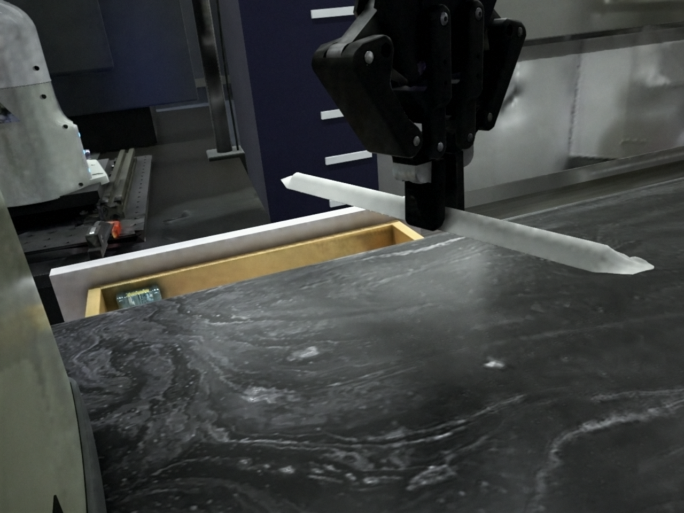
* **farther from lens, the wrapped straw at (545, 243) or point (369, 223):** point (369, 223)
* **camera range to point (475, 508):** 18.8 cm
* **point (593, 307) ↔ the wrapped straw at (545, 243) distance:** 8.4 cm
